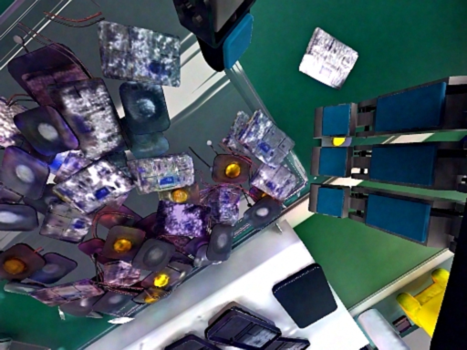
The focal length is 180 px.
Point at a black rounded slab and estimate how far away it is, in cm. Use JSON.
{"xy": [312, 285], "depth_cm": 27.5}
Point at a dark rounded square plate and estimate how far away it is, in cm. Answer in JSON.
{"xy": [142, 109], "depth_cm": 16.6}
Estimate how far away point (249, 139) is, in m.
0.200
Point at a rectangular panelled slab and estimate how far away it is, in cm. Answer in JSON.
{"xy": [167, 175], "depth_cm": 19.8}
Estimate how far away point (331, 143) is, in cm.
24.7
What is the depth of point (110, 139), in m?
0.168
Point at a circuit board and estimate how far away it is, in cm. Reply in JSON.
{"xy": [265, 138], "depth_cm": 20.4}
